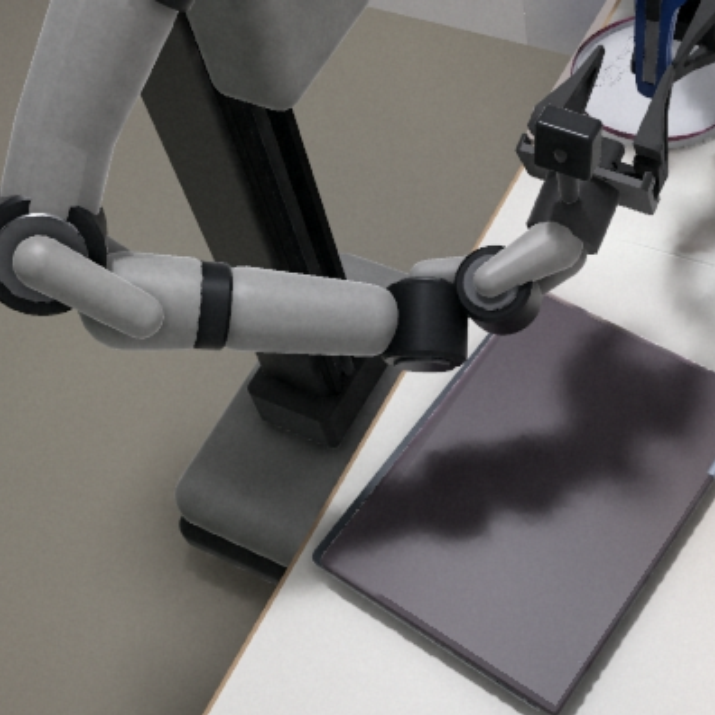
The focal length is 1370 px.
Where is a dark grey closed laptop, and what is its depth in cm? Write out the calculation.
Location: (522, 448)
Edges: (429, 406), (660, 561)
Span in pixels = sqrt((660 - 429)^2 + (561 - 406)^2) = 278 px
Physical span: about 23.8 cm
Depth = focal length * physical span / span in pixels = 1370 * 23.8 / 278 = 117.3 cm
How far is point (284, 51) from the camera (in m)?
1.174
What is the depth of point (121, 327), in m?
0.936
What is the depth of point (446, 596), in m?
1.088
